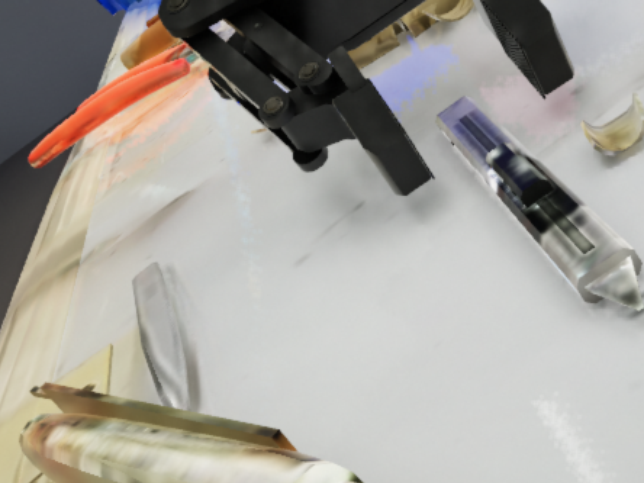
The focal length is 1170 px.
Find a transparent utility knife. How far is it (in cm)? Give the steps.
Pixel: (506, 163)
Opposite edges: (523, 228), (566, 185)
Apparent size = sqrt((566 - 523)**2 + (228 - 185)**2) = 61 px
Physical size ~ 1.1 cm
Distance from the camera = focal length * physical size / apparent size = 1170 * 1.1 / 61 = 21.1 cm
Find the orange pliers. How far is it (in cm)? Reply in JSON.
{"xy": [118, 95], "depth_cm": 55.4}
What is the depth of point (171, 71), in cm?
55.3
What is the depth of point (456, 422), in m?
0.169
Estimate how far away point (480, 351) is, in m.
0.181
